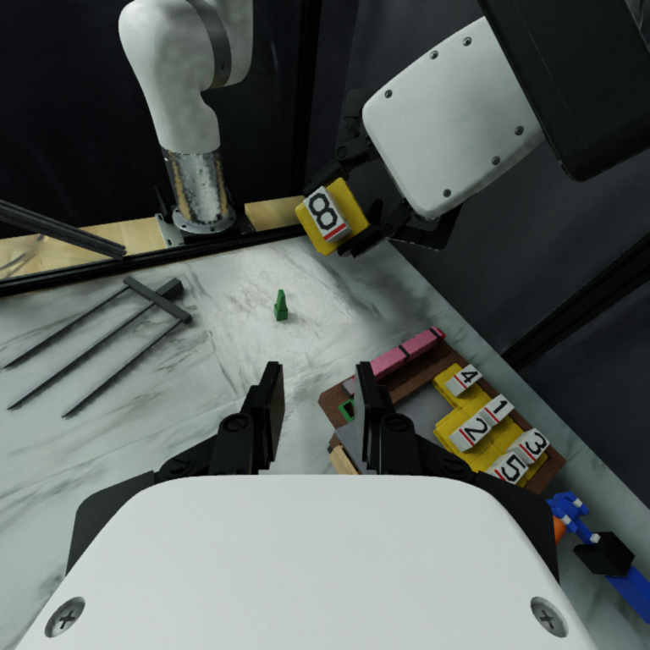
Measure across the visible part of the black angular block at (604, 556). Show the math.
True size: about 3.6 cm
Edges: (590, 570), (621, 541)
Apparent size = sqrt((621 - 590)^2 + (570 - 541)^2) = 42 px
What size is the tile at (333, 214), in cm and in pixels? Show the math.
True size: about 5.2 cm
Edges: (306, 233), (356, 200)
Apparent size = sqrt((356 - 306)^2 + (233 - 200)^2) = 60 px
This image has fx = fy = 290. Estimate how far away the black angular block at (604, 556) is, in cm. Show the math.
Depth = focal length * true size / apparent size = 290 * 3.6 / 42 = 24.9 cm
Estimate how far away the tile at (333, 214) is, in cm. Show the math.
Depth = focal length * true size / apparent size = 290 * 5.2 / 60 = 25.1 cm
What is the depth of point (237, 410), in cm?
40.5
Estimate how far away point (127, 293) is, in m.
0.497
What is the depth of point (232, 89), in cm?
61.7
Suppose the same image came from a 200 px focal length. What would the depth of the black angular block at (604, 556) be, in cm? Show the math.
Depth = focal length * true size / apparent size = 200 * 3.6 / 42 = 17.1 cm
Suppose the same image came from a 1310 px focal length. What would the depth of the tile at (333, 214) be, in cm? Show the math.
Depth = focal length * true size / apparent size = 1310 * 5.2 / 60 = 113.5 cm
